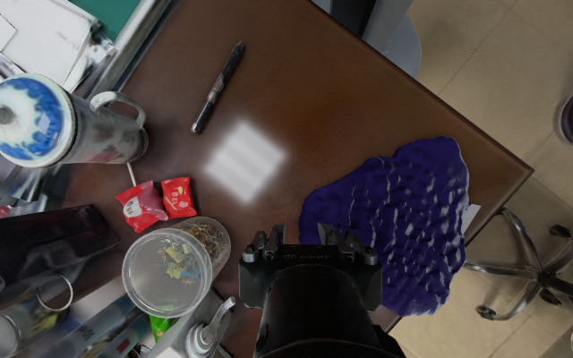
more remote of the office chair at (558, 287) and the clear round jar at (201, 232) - The office chair
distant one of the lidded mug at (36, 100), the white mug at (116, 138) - The white mug
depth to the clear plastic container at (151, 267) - 18.6 centimetres
